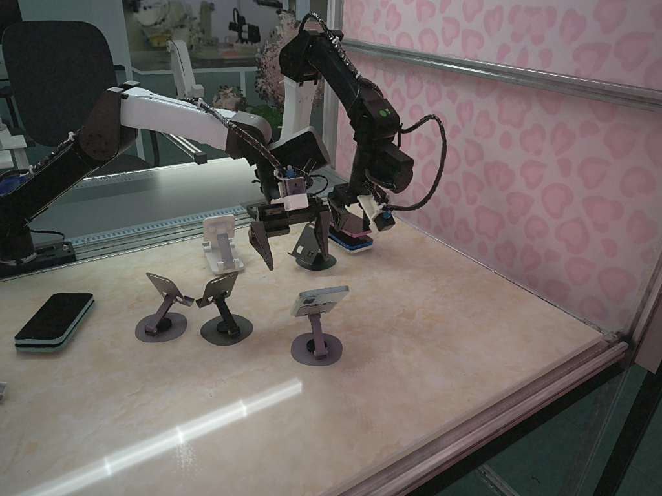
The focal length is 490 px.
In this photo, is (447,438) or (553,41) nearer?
(447,438)

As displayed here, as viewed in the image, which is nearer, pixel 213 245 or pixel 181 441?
pixel 181 441

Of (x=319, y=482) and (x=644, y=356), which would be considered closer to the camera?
(x=319, y=482)

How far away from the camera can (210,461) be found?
59.8 cm

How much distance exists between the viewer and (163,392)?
0.70 meters

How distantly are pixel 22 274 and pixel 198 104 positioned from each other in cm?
50.7

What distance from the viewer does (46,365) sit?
73.6 centimetres

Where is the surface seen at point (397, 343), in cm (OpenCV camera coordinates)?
(11.1, 16.0, 81.3)

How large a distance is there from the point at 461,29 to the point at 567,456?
132.1cm

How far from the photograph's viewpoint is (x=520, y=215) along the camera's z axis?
1062 millimetres

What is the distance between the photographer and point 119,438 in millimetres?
623

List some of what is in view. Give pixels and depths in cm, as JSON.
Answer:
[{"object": "white phone stand", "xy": [223, 259], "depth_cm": 98.4}]

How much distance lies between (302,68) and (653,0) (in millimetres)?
630

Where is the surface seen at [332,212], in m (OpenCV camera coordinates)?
(0.004, -0.079, 1.072)

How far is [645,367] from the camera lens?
35.31 inches

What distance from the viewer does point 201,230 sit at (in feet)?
3.82

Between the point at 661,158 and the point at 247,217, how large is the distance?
2.891ft

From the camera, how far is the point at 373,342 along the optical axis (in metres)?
0.81
